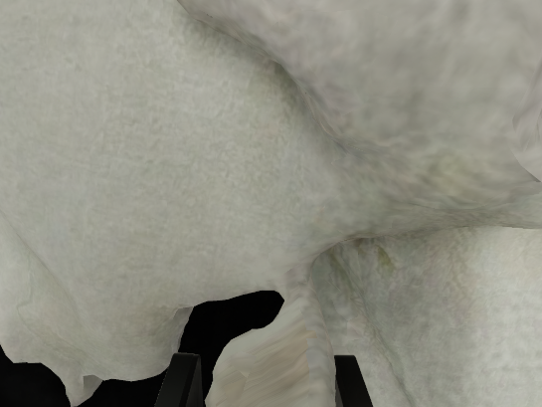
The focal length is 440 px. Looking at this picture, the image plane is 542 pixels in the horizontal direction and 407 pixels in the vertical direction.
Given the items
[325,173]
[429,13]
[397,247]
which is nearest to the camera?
[429,13]

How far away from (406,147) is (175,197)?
61 mm

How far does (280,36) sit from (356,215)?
5.3cm

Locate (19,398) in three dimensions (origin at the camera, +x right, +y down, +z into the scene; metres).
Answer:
(-0.094, 0.073, 0.158)

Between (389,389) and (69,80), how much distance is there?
0.142m

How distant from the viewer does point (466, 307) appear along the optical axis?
0.140 meters

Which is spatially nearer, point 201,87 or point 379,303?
point 201,87

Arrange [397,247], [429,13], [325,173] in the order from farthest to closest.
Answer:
1. [397,247]
2. [325,173]
3. [429,13]

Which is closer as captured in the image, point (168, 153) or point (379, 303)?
point (168, 153)

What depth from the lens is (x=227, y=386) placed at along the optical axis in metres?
0.089

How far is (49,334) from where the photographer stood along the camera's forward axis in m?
0.131

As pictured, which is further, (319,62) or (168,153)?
(168,153)

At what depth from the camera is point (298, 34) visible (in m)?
0.067

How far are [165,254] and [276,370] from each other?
4.6cm

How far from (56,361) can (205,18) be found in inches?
4.54

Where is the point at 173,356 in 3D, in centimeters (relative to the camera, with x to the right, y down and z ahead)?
(-2.5, 3.9, 11.0)

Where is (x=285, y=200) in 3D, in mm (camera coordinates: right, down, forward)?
(4, -1, 113)

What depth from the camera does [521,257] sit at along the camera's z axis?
0.463 ft

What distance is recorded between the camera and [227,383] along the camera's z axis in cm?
9.1

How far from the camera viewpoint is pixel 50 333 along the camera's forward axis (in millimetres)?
130

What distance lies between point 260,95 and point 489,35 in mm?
54

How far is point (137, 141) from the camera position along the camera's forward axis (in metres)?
0.111

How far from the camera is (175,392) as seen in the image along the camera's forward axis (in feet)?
0.321
